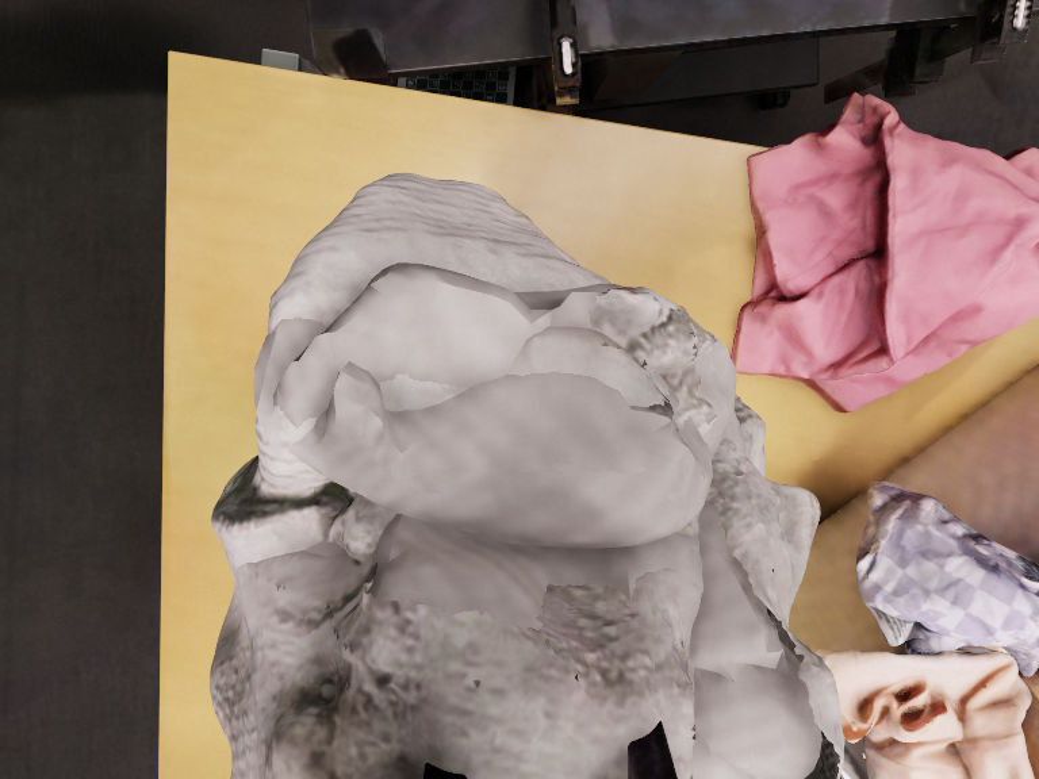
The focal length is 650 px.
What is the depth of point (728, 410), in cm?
15.7
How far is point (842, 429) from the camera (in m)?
0.48
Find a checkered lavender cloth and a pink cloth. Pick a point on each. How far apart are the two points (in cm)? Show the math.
Checkered lavender cloth: pixel (924, 556), depth ~ 35.0 cm
Pink cloth: pixel (951, 226), depth ~ 37.4 cm
Gap across the image ~ 18.6 cm
Depth gap = 37.4 - 35.0 = 2.4 cm
Distance = sqrt(gap across the image**2 + depth gap**2) = sqrt(18.6**2 + 2.4**2) = 18.8 cm
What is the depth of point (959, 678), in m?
0.35
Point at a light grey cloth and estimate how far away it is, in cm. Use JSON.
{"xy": [559, 483], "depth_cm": 13.0}
